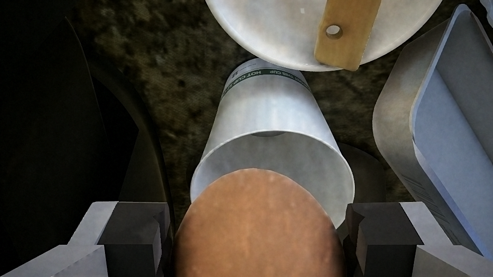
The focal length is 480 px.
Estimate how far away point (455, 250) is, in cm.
7.9
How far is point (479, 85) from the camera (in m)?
0.307
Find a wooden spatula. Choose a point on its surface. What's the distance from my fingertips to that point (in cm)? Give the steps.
Where the fingertips would meet: at (257, 227), depth ≈ 10.2 cm
Wooden spatula: at (358, 19), depth ≈ 24.0 cm
Ahead = object depth - fingertip depth = 24.0 - 10.2 = 13.8 cm
Right of the fingertips ≈ 5.4 cm
Down from the fingertips ≈ -7.8 cm
Straight-line distance = sqrt(ahead^2 + right^2 + down^2) = sqrt(13.8^2 + 5.4^2 + (-7.8)^2) = 16.7 cm
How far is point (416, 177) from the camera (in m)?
0.247
